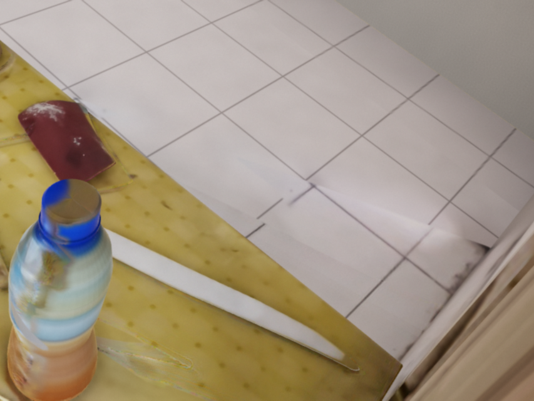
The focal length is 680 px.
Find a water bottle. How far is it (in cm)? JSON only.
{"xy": [61, 369], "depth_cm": 46.3}
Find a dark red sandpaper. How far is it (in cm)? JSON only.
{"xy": [54, 135], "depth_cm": 66.0}
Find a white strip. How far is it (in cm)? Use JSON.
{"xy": [179, 279], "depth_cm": 59.3}
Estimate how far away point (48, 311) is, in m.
0.403
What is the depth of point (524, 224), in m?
1.758
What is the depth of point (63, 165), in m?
0.645
